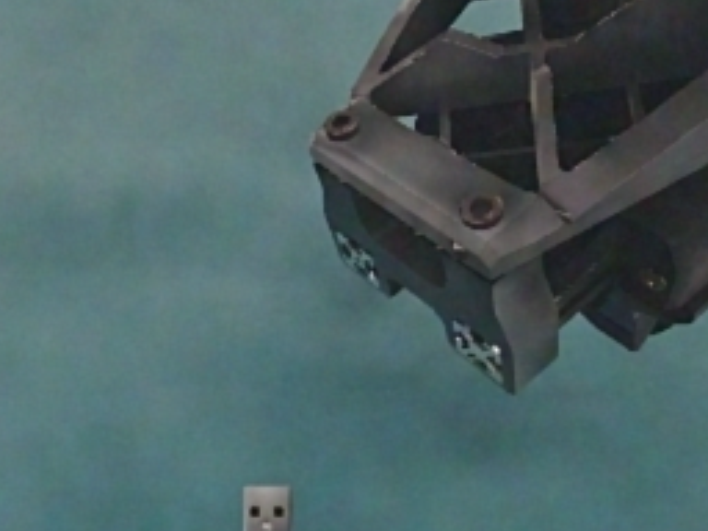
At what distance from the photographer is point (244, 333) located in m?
0.26

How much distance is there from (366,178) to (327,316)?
14.9 cm

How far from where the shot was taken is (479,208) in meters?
0.11

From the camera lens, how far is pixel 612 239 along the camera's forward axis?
0.13 meters

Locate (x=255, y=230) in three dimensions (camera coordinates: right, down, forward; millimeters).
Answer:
(-35, -12, 269)

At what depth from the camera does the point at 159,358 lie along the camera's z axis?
25.1cm

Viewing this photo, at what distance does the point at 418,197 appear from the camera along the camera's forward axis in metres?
0.11

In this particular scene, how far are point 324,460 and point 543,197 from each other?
162 millimetres

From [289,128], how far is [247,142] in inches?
0.64

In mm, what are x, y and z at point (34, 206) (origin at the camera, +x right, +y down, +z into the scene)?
(-114, -22, 261)

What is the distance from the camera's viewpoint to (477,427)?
25.8 centimetres

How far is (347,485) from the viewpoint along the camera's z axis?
0.809 ft

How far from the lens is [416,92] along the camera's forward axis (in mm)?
127

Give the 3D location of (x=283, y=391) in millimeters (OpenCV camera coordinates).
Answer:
(-24, 42, 253)

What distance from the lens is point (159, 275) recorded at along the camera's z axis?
0.26 meters

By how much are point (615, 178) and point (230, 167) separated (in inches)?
7.41
